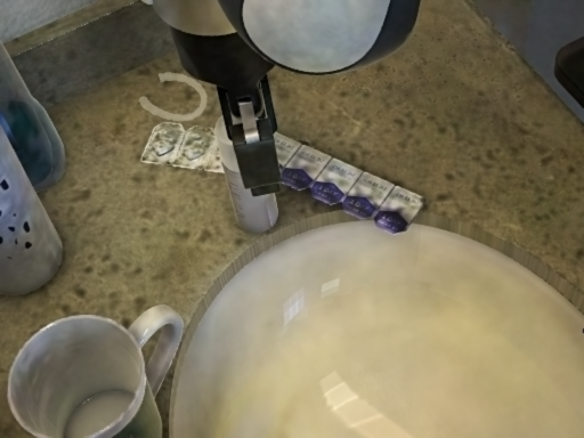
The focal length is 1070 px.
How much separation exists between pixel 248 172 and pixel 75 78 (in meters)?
0.311

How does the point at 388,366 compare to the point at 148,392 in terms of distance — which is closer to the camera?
the point at 148,392

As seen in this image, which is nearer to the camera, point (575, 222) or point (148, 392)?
point (148, 392)

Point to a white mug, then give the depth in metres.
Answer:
(73, 353), 0.755 metres

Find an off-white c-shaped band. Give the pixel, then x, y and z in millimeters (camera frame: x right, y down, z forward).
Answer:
(147, 103), at (-129, -103, 957)

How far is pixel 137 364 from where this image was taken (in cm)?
72.7

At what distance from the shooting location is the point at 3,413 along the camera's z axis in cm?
81.4

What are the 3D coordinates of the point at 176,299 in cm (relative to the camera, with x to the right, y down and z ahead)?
(-9.2, 6.4, 85.3)

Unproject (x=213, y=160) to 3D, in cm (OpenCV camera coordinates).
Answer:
(-6.7, -5.1, 92.5)

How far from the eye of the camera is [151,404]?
738 mm

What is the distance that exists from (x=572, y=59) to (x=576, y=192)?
0.150 m

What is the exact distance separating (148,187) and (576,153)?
36.0cm

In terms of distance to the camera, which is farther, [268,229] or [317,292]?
[317,292]

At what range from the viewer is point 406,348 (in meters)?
0.942

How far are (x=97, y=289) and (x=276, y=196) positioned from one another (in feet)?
0.543

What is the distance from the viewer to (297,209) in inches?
35.01

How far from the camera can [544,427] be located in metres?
0.881

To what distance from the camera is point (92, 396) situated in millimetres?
804

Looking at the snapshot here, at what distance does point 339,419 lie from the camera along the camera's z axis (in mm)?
938
